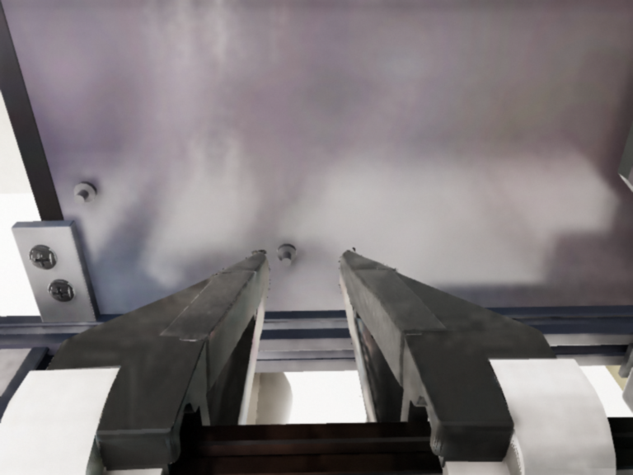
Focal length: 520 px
how far away is the light grey peg located at (89,191) from the camera in this shot
Report lengths in millimetres. Tell me briefly. -> 205 mm from the camera.
Depth estimate for the spot at pixel (557,373), please. Report lengths in millimetres. Tell me briefly. -> The camera is 84 mm from the spot at pixel (557,373).
How far is the spot at pixel (187,135) from where the picture was taken in millimetres? Tell me briefly. -> Depth: 199 mm.
How far from the camera would you say the spot at pixel (232,236) is in millimetres? Tell me briefly. -> The spot at pixel (232,236) sits about 221 mm away.
What's the camera's distance to the spot at pixel (291,350) in millimetres? Tell me briefly. -> Maybe 228 mm.
Estimate the camera's range to the spot at pixel (365,137). Report lengths in millimetres. Tell me briefly. -> It's about 201 mm away.
How far does the spot at pixel (365,137) sit from the light grey peg located at (89,191) in millimetres? Tell me briefly. -> Best guess: 110 mm.
